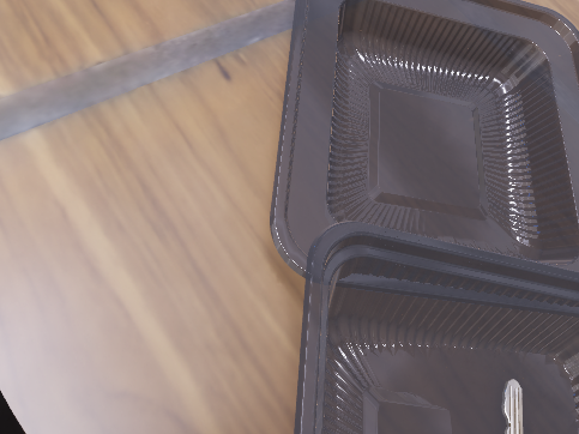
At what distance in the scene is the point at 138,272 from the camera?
0.659 ft

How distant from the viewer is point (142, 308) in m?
0.196

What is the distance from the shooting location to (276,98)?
0.806 feet

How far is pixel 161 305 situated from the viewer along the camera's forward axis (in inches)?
7.80

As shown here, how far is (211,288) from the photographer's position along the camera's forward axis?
8.03 inches

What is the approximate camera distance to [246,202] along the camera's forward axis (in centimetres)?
22.1

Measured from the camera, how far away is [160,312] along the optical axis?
0.197m

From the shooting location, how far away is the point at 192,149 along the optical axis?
0.225m

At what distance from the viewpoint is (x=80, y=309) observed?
19.2 centimetres

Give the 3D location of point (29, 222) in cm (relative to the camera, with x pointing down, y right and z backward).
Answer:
(-0.1, -8.8, -20.0)
